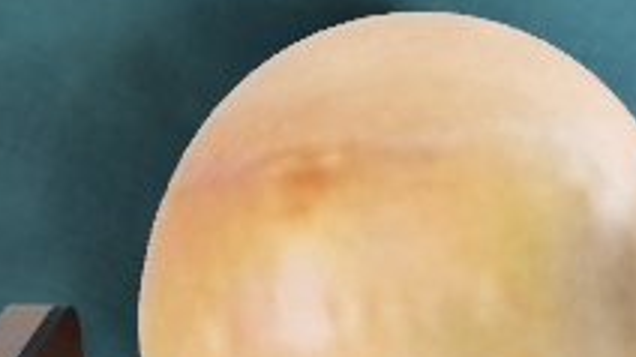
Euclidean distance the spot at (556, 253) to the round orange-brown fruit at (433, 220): 1.5 cm
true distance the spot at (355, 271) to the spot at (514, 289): 1.8 cm
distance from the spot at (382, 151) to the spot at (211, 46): 6.2 cm
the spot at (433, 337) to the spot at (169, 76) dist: 7.7 cm
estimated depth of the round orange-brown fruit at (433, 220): 14.9 cm
